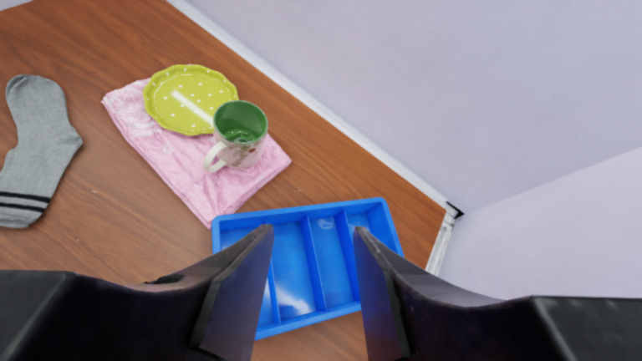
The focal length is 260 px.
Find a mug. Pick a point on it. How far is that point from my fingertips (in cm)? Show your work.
Where the fingertips would meet: at (312, 223), depth: about 13.9 cm
Mug: at (242, 155), depth: about 52.4 cm
Ahead = object depth - fingertip depth = 52.4 - 13.9 = 38.5 cm
Right of the fingertips: about -15.1 cm
Down from the fingertips: about -7.3 cm
Distance = sqrt(ahead^2 + right^2 + down^2) = sqrt(38.5^2 + (-15.1)^2 + (-7.3)^2) = 42.0 cm
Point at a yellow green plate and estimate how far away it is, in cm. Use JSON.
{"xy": [190, 95], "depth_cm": 61.1}
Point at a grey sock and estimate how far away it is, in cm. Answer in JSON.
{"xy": [34, 158], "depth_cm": 47.1}
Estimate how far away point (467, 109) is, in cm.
55.0
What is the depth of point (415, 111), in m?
0.62
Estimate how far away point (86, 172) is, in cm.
49.2
